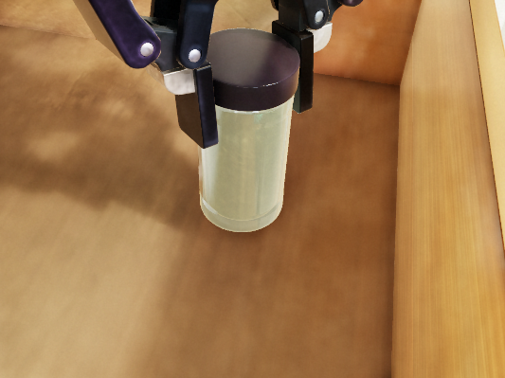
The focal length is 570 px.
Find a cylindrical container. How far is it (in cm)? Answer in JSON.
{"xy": [260, 136], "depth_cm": 23.9}
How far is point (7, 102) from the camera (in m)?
0.36
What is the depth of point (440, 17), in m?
0.28
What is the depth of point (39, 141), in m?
0.34
